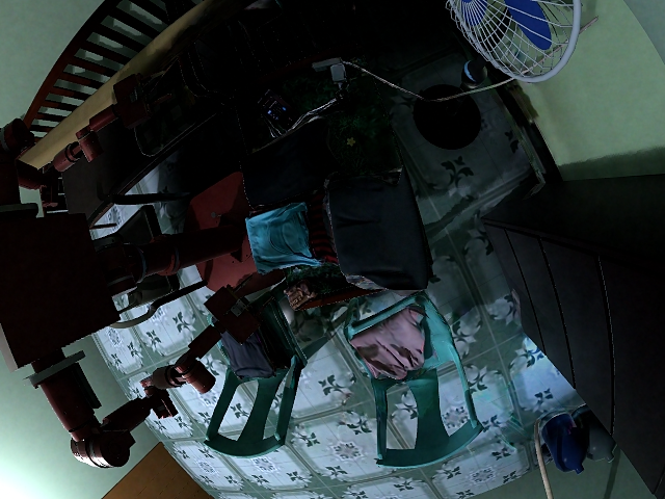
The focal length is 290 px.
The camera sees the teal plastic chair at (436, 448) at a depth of 723 mm.
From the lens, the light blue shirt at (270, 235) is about 895 mm away.
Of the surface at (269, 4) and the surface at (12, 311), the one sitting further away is the surface at (269, 4).
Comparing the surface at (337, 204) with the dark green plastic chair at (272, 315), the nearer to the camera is the surface at (337, 204).
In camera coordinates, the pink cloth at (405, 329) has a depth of 1004 mm.
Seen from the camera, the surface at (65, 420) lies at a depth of 340 mm.
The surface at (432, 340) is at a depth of 1024 mm.
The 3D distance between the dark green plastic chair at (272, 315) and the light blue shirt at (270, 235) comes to 390 mm.
